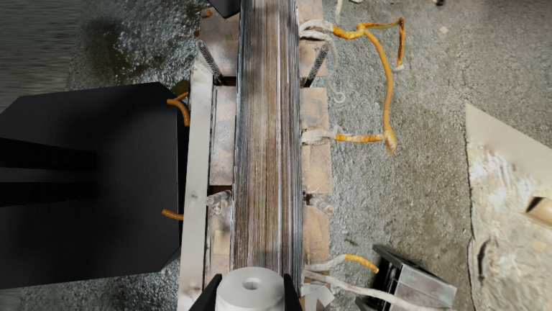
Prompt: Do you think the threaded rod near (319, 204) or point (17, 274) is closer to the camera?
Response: the threaded rod near (319, 204)

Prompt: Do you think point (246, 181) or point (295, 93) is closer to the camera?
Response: point (246, 181)

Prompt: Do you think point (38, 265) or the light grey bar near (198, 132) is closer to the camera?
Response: the light grey bar near (198, 132)

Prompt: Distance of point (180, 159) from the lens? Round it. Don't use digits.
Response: fifty-five centimetres

